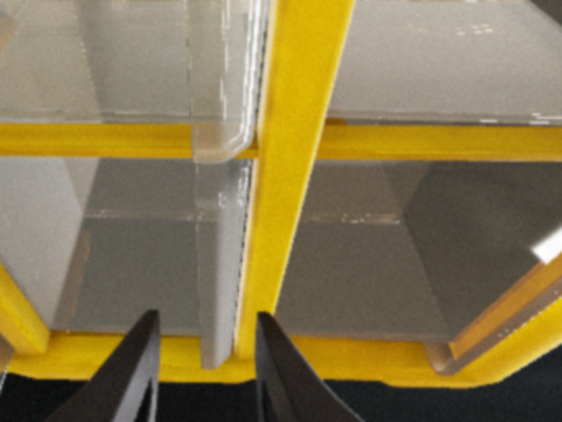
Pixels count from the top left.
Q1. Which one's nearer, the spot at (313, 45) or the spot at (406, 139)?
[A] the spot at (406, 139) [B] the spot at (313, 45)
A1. [B]

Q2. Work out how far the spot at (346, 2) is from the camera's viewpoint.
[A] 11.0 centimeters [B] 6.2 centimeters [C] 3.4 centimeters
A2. [B]

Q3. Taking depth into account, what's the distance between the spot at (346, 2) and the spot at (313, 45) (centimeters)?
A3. 0.8 centimeters

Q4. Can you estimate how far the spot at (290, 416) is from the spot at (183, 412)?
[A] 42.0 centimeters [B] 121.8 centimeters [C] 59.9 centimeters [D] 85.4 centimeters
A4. [B]

